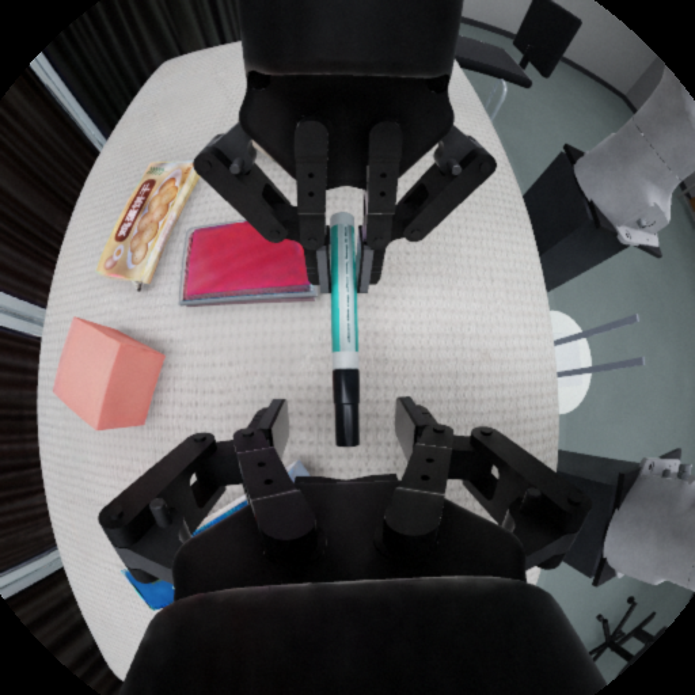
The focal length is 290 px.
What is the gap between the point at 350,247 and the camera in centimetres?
17.6

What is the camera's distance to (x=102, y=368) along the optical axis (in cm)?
16.3

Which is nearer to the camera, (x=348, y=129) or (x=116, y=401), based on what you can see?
(x=348, y=129)

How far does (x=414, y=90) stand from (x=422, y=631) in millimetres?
131

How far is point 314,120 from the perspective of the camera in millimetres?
79

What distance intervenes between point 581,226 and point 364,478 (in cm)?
46.4

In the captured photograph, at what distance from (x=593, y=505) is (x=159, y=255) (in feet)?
1.97

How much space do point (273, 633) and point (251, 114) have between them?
131 millimetres

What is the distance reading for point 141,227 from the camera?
0.757ft

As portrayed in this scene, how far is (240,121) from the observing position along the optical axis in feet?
0.27

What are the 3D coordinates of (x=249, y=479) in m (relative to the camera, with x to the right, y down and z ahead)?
(-0.026, 0.035, 0.070)

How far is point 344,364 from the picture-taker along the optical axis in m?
0.16

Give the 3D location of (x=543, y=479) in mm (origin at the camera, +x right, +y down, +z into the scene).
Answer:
(59, 40, 69)

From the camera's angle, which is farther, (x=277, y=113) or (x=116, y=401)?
(x=116, y=401)

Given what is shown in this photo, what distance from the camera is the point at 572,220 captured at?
12.88 inches

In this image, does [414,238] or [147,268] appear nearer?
[414,238]

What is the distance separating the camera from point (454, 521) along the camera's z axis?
0.06 metres
